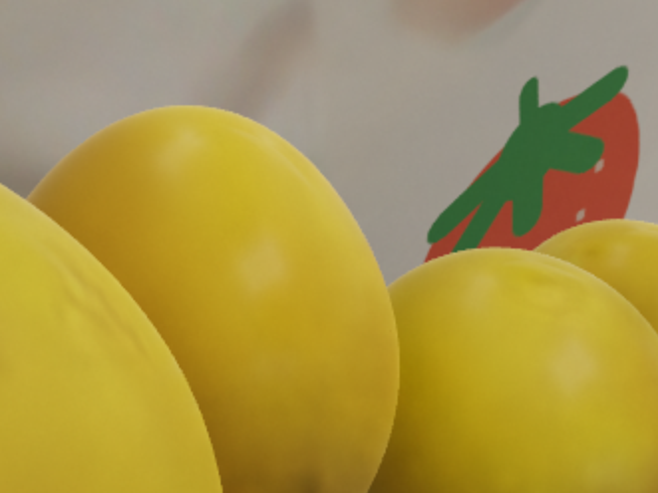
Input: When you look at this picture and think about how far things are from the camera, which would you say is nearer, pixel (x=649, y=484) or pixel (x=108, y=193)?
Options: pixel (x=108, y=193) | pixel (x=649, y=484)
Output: pixel (x=108, y=193)
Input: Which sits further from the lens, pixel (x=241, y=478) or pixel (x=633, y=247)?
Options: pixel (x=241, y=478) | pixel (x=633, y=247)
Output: pixel (x=633, y=247)
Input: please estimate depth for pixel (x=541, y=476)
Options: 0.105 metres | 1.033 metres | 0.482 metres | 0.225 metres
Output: 0.225 metres
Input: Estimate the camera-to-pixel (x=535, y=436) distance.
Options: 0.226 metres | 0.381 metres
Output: 0.226 metres
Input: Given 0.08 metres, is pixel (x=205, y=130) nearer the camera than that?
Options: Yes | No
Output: No
